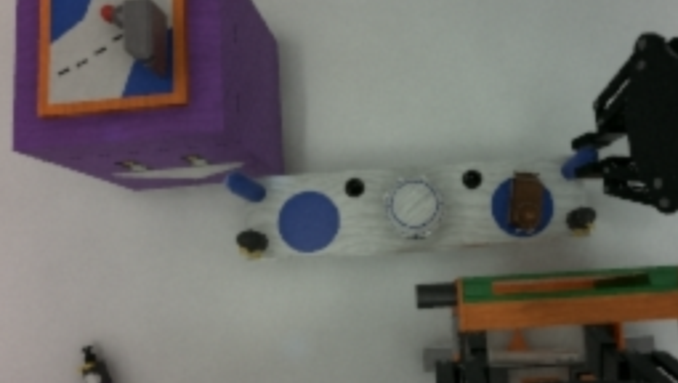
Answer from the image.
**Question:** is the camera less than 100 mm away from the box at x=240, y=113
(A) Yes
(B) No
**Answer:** (B) No

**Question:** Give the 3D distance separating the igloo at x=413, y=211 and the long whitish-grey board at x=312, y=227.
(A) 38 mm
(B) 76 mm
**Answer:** (B) 76 mm

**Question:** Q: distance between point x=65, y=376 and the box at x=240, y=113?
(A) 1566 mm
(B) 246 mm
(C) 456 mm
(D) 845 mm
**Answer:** (B) 246 mm

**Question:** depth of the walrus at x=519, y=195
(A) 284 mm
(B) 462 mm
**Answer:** (A) 284 mm

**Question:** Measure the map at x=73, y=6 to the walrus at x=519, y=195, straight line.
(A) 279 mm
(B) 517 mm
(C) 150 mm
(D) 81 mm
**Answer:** (A) 279 mm

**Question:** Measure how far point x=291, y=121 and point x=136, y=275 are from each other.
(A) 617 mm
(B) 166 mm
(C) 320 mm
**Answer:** (B) 166 mm

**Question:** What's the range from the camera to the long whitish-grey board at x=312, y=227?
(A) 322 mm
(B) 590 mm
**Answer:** (A) 322 mm

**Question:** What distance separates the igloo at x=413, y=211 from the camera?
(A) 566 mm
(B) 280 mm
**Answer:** (B) 280 mm

